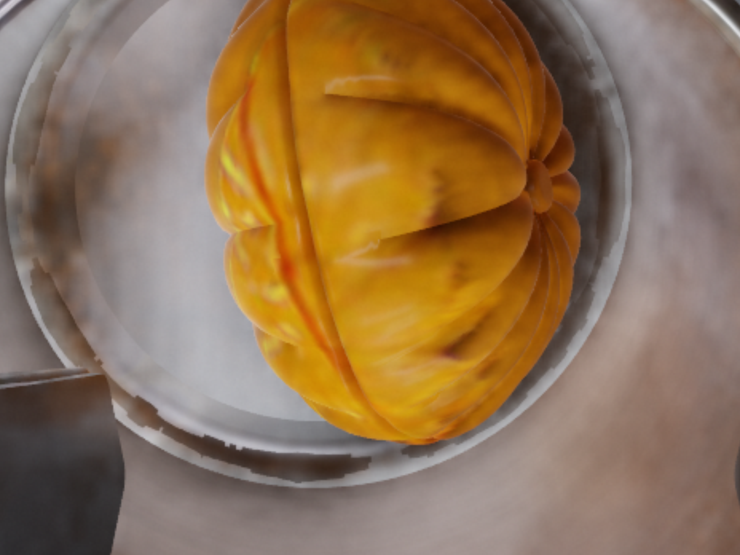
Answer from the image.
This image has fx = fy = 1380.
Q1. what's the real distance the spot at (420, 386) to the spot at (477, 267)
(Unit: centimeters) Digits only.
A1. 1.5

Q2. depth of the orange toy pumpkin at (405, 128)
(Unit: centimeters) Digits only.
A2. 13.4

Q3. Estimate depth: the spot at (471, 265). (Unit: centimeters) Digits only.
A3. 13.7

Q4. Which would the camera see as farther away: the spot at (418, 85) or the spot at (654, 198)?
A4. spot at (654, 198)

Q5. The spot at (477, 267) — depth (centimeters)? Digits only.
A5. 13.8

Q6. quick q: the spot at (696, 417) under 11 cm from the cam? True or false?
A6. False.

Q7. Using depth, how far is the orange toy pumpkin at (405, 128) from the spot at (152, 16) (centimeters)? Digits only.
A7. 5.4

